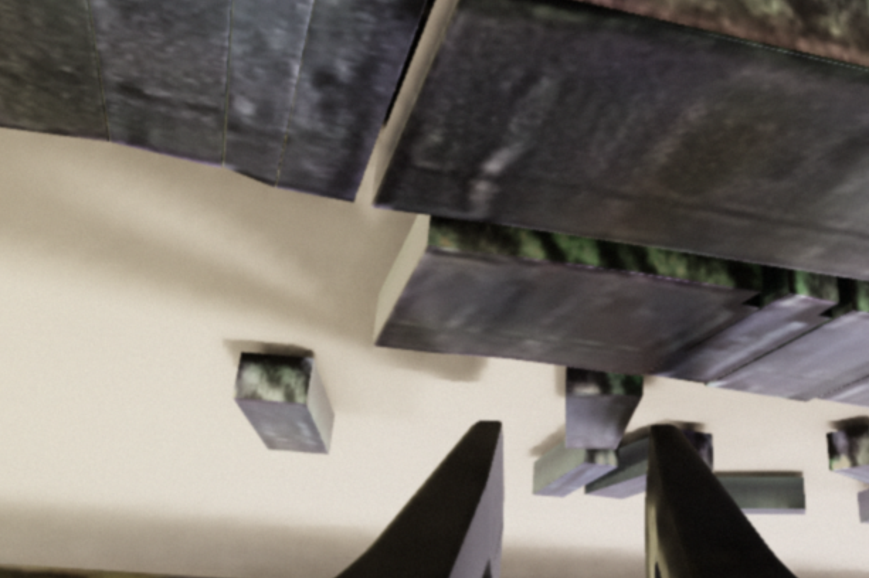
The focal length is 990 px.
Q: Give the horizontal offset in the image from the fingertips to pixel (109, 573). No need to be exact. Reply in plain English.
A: The horizontal offset in the image from the tool tip to pixel (109, 573) is 15 centimetres to the left.
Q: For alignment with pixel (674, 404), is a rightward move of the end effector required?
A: Yes
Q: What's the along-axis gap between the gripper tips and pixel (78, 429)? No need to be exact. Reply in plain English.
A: To be level with pixel (78, 429), the gripper must still advance 3 centimetres.
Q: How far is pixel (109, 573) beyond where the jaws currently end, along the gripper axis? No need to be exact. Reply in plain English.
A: In the gripper's forward direction, the gap from the tips to pixel (109, 573) measures 13 centimetres.
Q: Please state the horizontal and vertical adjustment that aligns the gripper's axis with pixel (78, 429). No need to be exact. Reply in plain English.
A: To line the gripper up with pixel (78, 429) in its own frame, it should move 7 centimetres to the left and 2 centimetres down.
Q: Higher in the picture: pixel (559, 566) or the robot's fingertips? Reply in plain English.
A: The robot's fingertips are higher in the picture.
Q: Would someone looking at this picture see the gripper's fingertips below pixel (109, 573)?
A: No.
